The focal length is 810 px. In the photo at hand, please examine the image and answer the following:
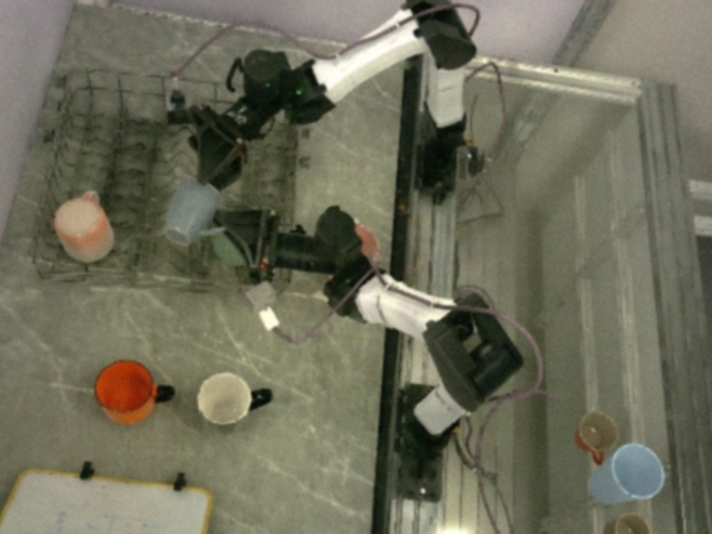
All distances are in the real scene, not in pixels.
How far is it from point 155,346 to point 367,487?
441mm

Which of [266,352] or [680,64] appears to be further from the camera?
[680,64]

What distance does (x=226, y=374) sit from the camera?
1.295 meters

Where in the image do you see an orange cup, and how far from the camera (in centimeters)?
(134,386), 137.1 centimeters

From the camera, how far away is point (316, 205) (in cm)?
158.4

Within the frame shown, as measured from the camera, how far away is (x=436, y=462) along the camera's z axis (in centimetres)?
137.5

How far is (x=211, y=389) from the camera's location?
1.329 metres

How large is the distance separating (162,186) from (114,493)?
1.919 feet

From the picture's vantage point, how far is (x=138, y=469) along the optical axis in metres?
1.322

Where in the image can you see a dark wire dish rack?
(67,107)

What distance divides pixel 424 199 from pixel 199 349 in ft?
1.772

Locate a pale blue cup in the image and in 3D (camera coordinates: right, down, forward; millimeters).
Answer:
[605,485], at (414, 362, 1334)

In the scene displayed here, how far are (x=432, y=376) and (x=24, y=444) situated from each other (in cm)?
70.0

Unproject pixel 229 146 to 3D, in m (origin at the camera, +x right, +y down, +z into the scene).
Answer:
(-0.191, -0.182, 1.215)

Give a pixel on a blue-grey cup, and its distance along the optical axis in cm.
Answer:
(186, 209), 121.2 cm

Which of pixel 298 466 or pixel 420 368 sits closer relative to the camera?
pixel 298 466

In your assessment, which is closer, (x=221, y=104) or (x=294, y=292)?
(x=294, y=292)

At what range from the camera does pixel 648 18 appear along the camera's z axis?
179.1cm

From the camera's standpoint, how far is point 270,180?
1579 millimetres

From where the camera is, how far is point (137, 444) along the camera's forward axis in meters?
1.339

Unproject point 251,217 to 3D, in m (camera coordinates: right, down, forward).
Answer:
(-0.161, -0.076, 1.241)
